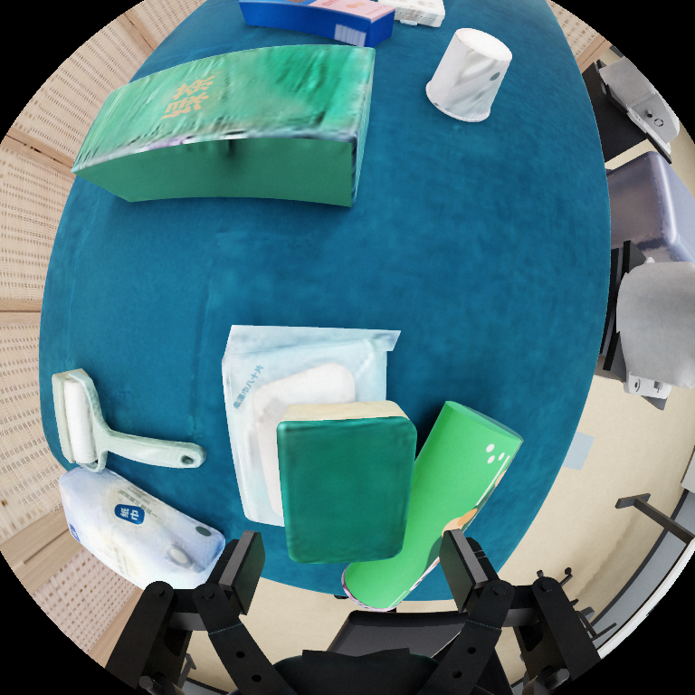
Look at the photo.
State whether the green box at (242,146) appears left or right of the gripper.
That's left.
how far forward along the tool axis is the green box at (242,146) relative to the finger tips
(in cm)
3.0 cm along the approach axis.
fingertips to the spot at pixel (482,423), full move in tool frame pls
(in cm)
The hand-frame displacement from the fingertips to the spot at pixel (482,423) is 8.5 cm to the right, 4.0 cm up and 5.3 cm forward.
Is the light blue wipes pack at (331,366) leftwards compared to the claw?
Yes.
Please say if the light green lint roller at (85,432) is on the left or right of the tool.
Looks like left.
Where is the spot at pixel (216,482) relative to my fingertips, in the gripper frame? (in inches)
It's 5.2 in to the left, 1.9 in down and 4.6 in forward.
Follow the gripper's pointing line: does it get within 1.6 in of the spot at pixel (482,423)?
No.
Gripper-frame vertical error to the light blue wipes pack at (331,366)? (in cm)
Move 7.8 cm up.
